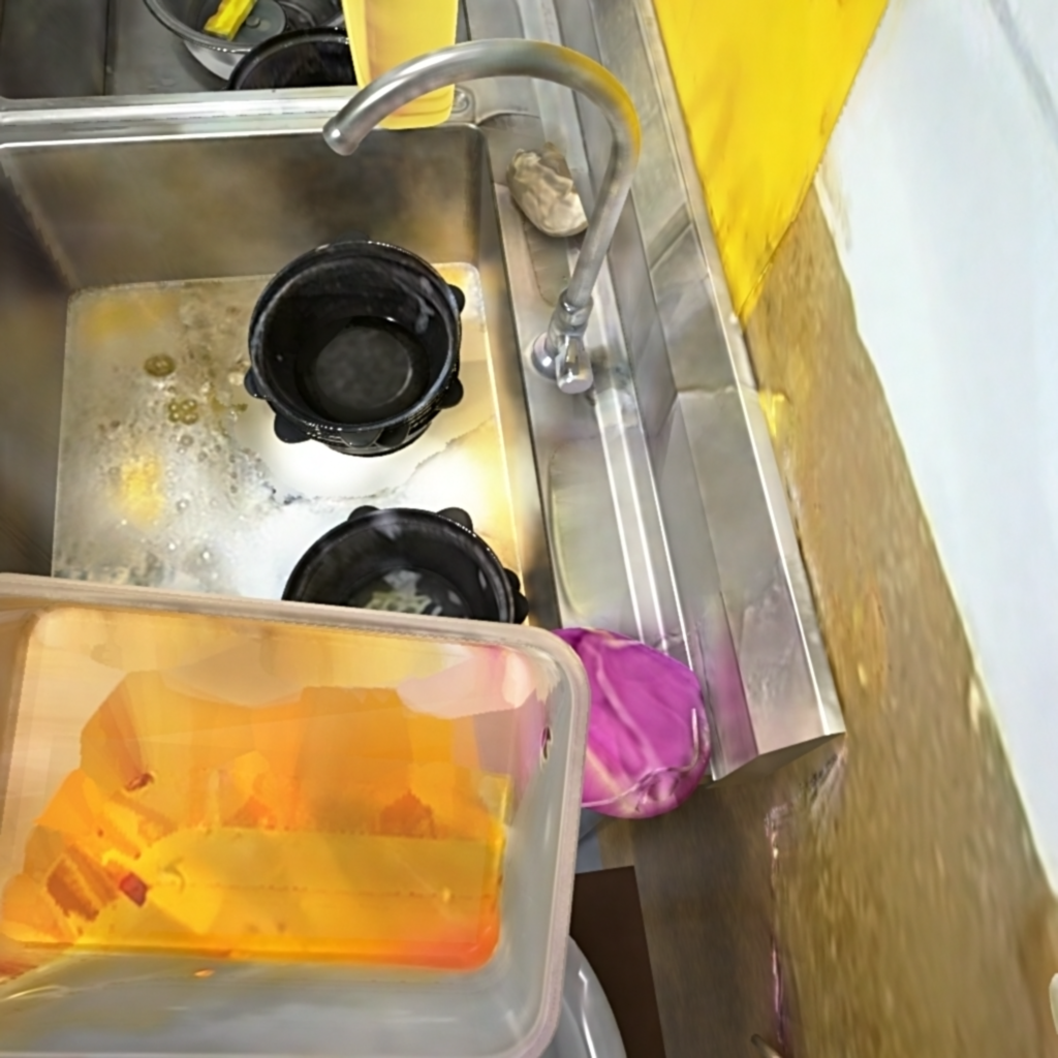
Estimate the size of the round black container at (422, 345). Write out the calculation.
Physical size ≈ 19.6 cm
Endpoints: (282, 409), (428, 262)
Size in pixels = √((428 - 282)² + (409 - 262)²) = 207 px
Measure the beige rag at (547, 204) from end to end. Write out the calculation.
Physical size ≈ 7.7 cm
Endpoints: (528, 149), (559, 236)
Size in pixels = √((559 - 528)² + (236 - 149)²) = 92 px
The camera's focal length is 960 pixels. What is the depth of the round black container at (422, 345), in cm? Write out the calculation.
Distance from the camera = focal length · physical size / size in pixels = 960 · 19.6 / 207 = 90.9 cm
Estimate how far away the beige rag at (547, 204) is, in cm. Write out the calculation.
Distance from the camera = focal length · physical size / size in pixels = 960 · 7.7 / 92 = 80.3 cm
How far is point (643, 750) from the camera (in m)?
0.604
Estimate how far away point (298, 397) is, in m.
0.924
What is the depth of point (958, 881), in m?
0.407
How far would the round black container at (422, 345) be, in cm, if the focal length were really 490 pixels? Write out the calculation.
Distance from the camera = focal length · physical size / size in pixels = 490 · 19.6 / 207 = 46.4 cm
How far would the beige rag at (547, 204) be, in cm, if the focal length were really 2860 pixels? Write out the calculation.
Distance from the camera = focal length · physical size / size in pixels = 2860 · 7.7 / 92 = 239.4 cm
